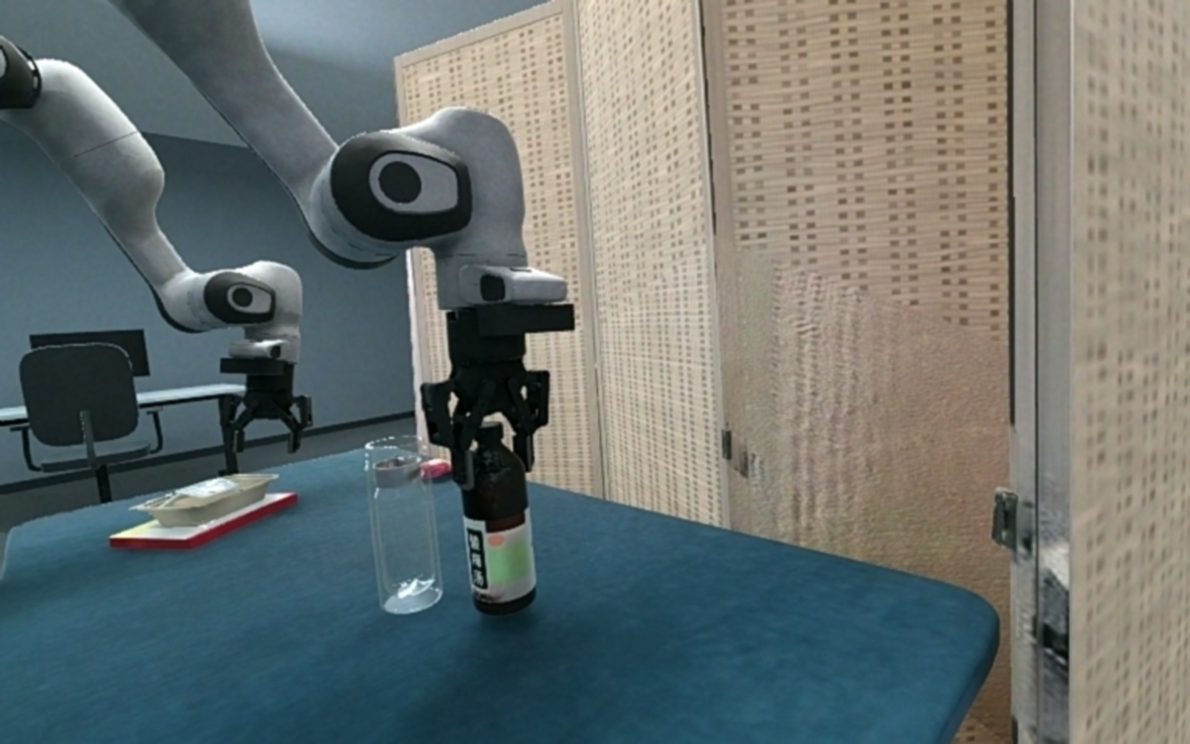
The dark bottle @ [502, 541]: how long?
approximately 169mm
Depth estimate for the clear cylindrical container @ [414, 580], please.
approximately 596mm
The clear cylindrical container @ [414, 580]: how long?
approximately 190mm
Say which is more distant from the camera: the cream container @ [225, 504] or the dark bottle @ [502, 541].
the cream container
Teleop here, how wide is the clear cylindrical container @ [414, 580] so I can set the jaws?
approximately 65mm
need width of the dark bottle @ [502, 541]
approximately 64mm
